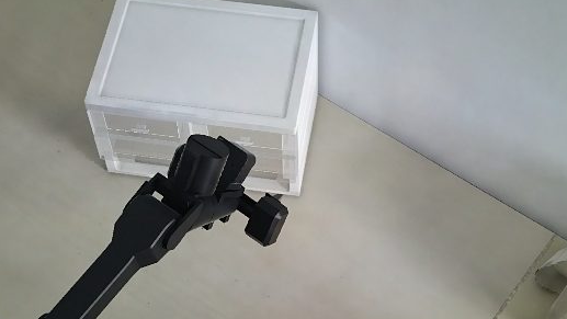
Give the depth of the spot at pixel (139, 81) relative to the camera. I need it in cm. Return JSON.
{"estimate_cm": 188}
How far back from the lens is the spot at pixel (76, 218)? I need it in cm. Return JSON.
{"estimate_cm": 201}
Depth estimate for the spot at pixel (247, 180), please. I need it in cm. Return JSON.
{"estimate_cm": 203}
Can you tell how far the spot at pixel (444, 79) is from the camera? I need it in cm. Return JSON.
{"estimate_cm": 186}
